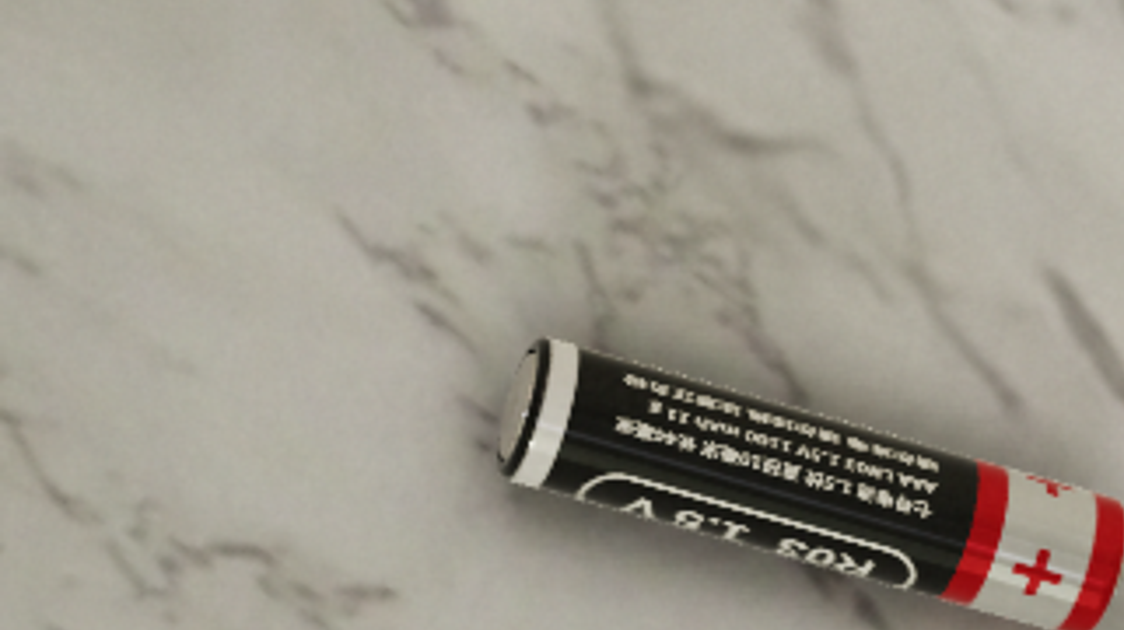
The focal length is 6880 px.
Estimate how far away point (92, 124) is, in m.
0.47
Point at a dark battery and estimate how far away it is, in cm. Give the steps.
Position in the image: (765, 456)
Edges: (505, 402), (1123, 575)
Size in pixels = √((1123 - 505)² + (575 - 402)²) = 642 px
Real size ≈ 4.5 cm
Depth = focal length · real size / size in pixels = 6880 · 4.5 / 642 = 48.2 cm
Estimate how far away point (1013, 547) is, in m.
0.48
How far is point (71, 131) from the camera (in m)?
0.47
